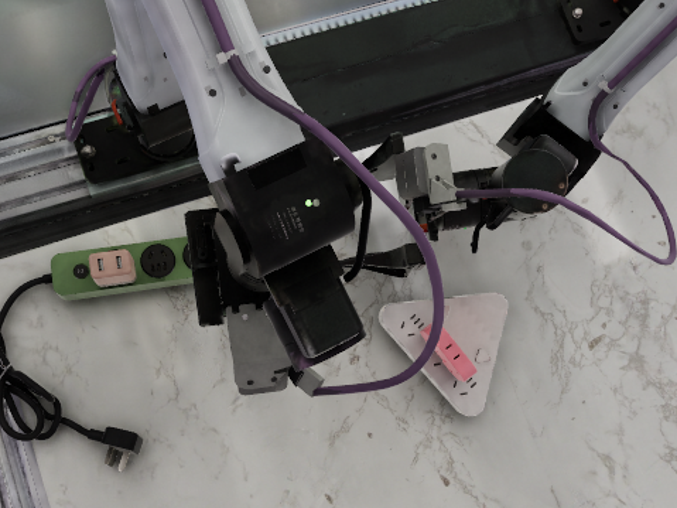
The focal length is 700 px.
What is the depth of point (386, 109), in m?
0.83
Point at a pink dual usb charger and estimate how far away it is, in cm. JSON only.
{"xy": [118, 273], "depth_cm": 69.0}
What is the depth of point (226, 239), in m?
0.43
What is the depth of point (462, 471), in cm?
76.7
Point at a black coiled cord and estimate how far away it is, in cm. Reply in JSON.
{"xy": [17, 387], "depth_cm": 72.6}
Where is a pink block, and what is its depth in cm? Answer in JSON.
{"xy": [451, 358], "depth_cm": 69.2}
